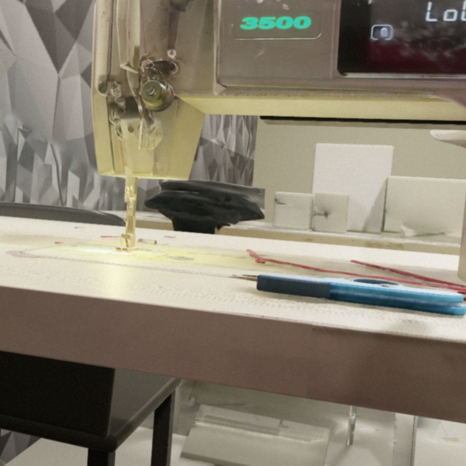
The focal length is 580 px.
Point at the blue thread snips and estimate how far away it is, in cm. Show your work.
Position in the image: (406, 298)
Endpoints: (231, 274), (461, 303)
Size in pixels = sqrt((461 - 231)**2 + (303 - 274)**2) = 232 px
Real size ~ 12.5 cm
Depth = focal length * real size / size in pixels = 580 * 12.5 / 232 = 31.2 cm
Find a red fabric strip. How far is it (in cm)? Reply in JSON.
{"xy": [397, 271], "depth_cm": 46.2}
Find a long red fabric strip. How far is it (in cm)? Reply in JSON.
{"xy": [254, 255], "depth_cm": 52.5}
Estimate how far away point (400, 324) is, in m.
0.275
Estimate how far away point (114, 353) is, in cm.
29.3
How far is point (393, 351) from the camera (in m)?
0.256
